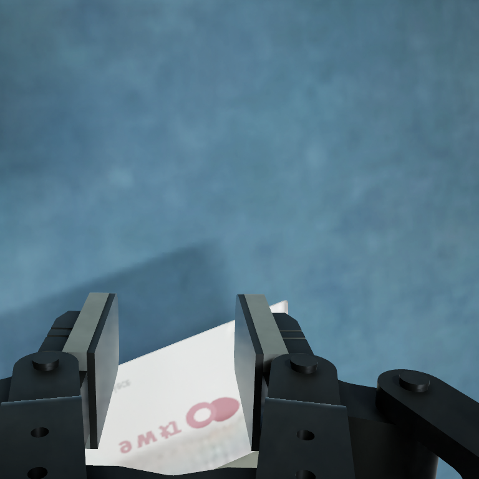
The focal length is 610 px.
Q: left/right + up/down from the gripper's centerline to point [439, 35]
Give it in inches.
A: Right by 5 inches, up by 3 inches.
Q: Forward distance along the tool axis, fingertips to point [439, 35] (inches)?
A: 6 inches.
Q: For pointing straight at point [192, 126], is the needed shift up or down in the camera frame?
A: Up.
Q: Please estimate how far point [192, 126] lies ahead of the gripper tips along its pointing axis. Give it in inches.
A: 5 inches.
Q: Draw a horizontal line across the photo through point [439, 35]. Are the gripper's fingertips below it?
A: Yes.
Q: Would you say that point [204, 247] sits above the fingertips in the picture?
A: Yes.
